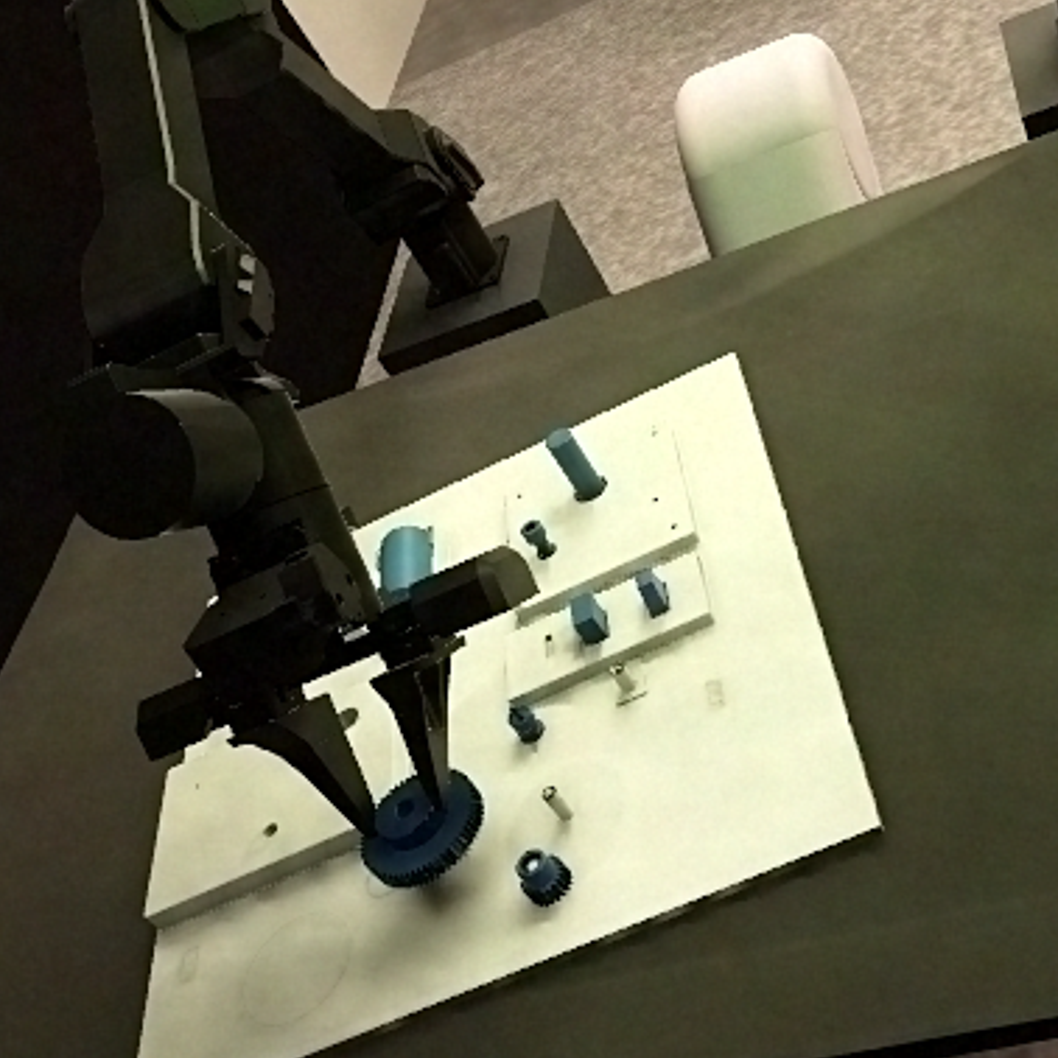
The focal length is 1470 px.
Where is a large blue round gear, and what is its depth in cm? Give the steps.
Location: (438, 846)
Opposite edges: (375, 876), (470, 781)
Size in the image = √((470 - 375)² + (876 - 781)²) = 134 px
Physical size ≈ 6.1 cm
Distance = focal length × physical size / size in the image = 1470 × 6.1 / 134 = 66.9 cm
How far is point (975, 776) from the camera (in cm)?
63.1
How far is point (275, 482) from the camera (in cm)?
64.4
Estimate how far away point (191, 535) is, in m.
1.059
